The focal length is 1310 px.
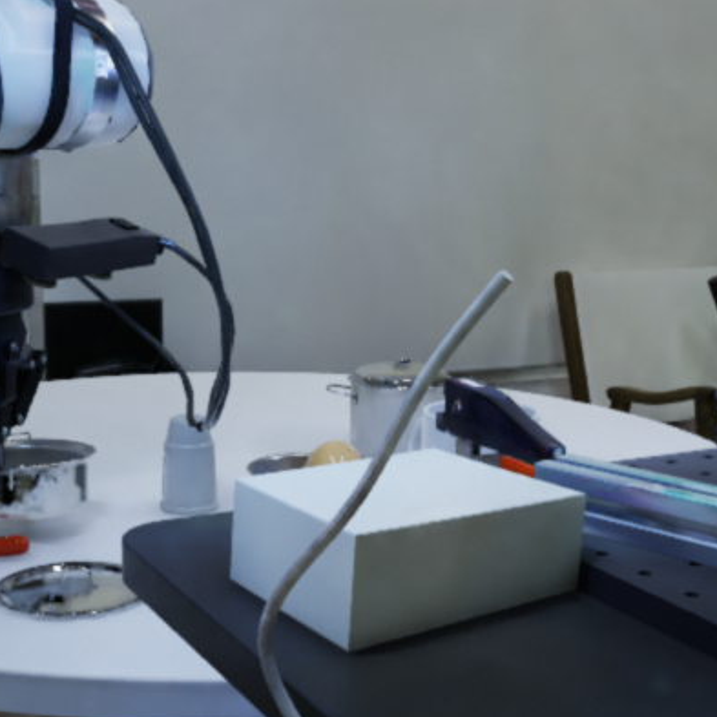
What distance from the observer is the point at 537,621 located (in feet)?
1.55

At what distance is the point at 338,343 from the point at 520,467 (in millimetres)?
1813

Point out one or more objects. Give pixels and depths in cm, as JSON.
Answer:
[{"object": "fork", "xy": [19, 540], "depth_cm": 88.4}, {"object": "metal cookware", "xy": [72, 586], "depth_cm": 81.9}, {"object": "low steel pot", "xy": [30, 467], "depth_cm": 87.1}]

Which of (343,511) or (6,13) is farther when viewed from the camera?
(6,13)

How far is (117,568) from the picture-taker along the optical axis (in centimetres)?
85.8

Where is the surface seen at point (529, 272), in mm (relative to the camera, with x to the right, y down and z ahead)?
(336, -167, 2574)

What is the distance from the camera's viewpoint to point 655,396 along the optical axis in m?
2.26

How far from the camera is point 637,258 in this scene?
2680 millimetres

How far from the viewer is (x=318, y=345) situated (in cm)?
240.2

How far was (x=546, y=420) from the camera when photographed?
1.34 metres

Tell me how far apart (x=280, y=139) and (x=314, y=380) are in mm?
872

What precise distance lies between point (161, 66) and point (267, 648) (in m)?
1.93

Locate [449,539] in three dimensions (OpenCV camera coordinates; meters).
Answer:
(0.032, 0.064, 0.459)

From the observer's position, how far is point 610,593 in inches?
19.27

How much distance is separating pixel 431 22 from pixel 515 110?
0.783 ft

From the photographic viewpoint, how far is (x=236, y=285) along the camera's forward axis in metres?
2.31
